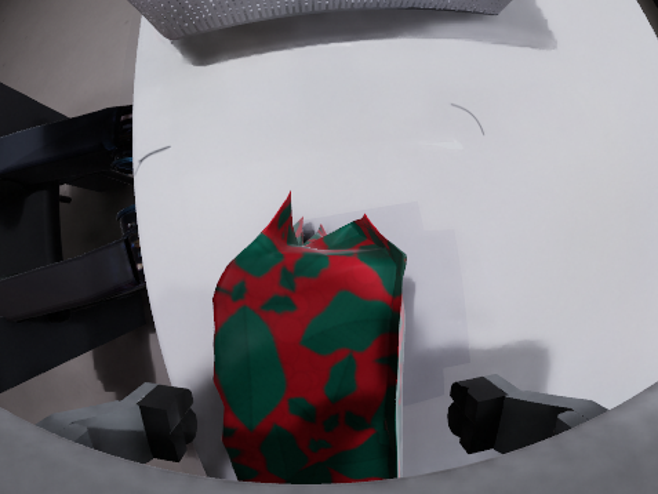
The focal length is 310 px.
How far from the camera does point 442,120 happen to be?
0.203 metres

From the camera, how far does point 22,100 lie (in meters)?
0.399

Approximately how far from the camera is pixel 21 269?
1.568 feet

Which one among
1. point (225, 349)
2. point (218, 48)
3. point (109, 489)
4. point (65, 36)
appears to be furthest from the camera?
point (65, 36)

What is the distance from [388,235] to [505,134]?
5.07 inches

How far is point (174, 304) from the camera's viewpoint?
0.196m

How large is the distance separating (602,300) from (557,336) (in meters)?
0.069

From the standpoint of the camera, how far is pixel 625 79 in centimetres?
21.3

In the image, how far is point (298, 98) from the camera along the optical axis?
7.81 inches

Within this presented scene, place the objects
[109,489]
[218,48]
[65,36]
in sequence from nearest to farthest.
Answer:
[109,489]
[218,48]
[65,36]

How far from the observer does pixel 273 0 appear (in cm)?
17.3

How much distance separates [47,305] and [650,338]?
0.901 meters

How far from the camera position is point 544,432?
5.4 centimetres

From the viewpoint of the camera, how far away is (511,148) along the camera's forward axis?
0.205 m

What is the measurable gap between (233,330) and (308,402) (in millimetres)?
40

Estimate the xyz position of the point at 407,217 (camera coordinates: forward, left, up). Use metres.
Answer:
(0.202, -0.053, 0.020)

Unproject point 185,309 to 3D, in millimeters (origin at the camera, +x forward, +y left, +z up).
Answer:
(196, 100, -44)

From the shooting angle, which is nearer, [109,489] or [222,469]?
[109,489]

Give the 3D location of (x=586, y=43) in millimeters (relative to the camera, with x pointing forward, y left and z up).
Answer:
(210, -299, 234)

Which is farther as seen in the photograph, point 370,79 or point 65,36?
point 65,36

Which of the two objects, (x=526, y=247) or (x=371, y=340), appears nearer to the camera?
(x=371, y=340)

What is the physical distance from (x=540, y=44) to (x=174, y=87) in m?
0.336

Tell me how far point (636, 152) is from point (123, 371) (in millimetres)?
1465
